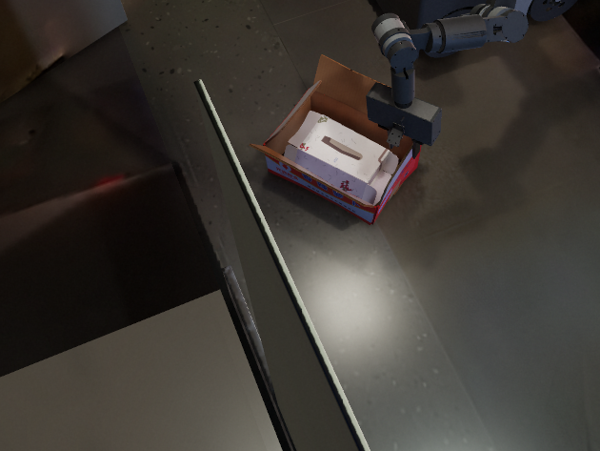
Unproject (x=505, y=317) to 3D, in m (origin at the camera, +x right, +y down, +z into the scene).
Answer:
(0.476, 0.213, 1.750)

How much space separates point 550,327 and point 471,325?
18.0cm

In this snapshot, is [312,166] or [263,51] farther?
[263,51]

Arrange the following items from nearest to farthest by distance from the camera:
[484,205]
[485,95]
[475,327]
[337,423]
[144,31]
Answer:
[337,423]
[475,327]
[484,205]
[485,95]
[144,31]

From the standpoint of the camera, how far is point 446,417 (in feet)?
5.430

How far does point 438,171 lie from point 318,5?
0.661 meters

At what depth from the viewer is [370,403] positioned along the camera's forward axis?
1676 mm

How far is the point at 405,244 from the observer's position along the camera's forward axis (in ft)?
6.058

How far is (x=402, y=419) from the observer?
1.658 metres

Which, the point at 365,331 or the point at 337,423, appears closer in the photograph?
the point at 337,423

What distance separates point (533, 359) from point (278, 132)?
0.781 metres

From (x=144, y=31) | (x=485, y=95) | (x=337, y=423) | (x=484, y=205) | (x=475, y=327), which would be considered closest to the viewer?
(x=337, y=423)

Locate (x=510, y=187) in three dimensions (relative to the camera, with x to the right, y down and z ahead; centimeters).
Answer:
(54.0, -9.7, 190.7)

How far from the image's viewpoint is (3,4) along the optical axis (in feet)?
6.122

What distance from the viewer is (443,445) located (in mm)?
1628

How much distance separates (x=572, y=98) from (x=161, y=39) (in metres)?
1.177

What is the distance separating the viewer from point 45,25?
78.74 inches

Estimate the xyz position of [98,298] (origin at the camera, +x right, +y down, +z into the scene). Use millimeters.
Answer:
(-470, 170, 1817)

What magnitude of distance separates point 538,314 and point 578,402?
0.212 meters

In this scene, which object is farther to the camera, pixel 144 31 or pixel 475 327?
pixel 144 31

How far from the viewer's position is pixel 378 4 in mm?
2137

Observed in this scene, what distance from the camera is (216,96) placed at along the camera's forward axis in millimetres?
2075

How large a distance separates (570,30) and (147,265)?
53.66 inches
